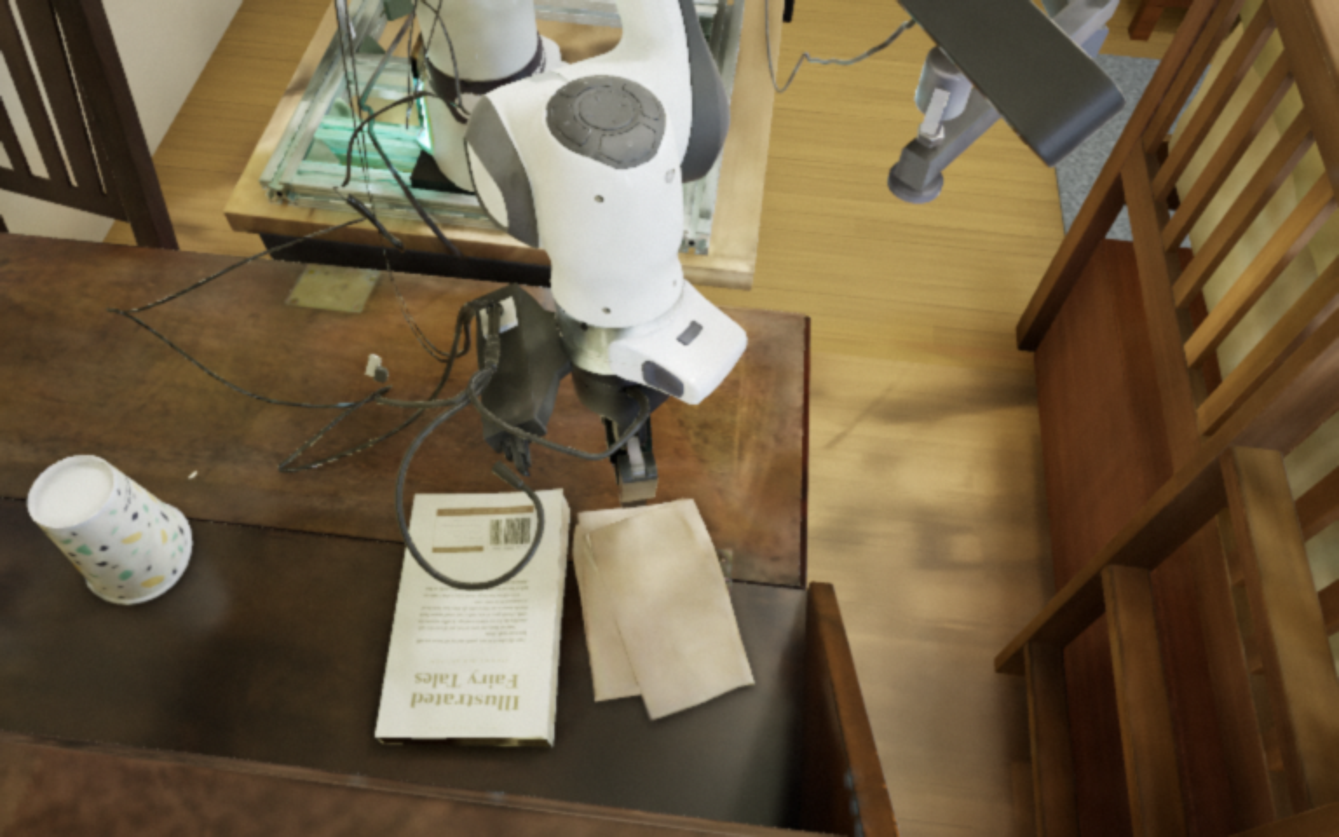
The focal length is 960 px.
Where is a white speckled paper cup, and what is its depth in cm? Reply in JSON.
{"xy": [140, 539], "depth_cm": 73.1}
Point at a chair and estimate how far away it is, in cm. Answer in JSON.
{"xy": [98, 51], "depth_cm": 112.7}
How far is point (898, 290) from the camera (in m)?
2.031
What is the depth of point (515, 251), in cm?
108.1
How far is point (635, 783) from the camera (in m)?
0.702
